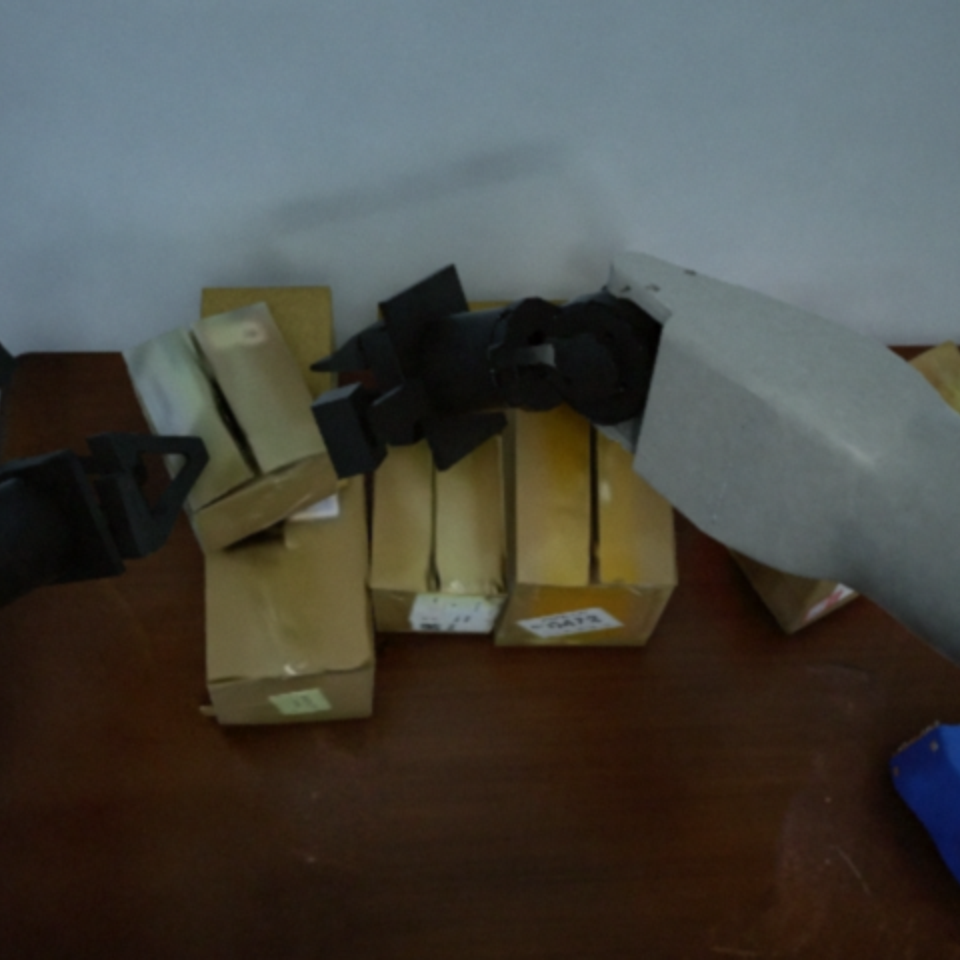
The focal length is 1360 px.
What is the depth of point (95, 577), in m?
0.703
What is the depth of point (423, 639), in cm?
90.7
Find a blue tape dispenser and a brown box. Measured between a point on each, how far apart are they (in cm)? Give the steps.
Blue tape dispenser: at (959, 795), depth: about 82.4 cm
Brown box: at (291, 587), depth: about 81.8 cm
Difference across the image: about 42.3 cm
Depth difference = 82.4 - 81.8 = 0.6 cm
Total distance = sqrt(difference across the image^2 + depth difference^2) = sqrt(42.3^2 + 0.6^2) = 42.3 cm
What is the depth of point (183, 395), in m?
0.794
